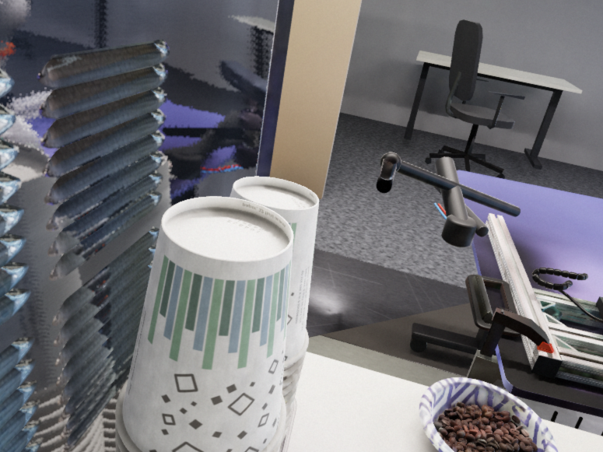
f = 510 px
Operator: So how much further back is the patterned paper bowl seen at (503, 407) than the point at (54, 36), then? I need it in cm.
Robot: 43.3 centimetres
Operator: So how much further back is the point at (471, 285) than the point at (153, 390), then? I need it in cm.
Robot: 85.7 centimetres
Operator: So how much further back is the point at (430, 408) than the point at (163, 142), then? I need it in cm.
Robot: 28.8 centimetres
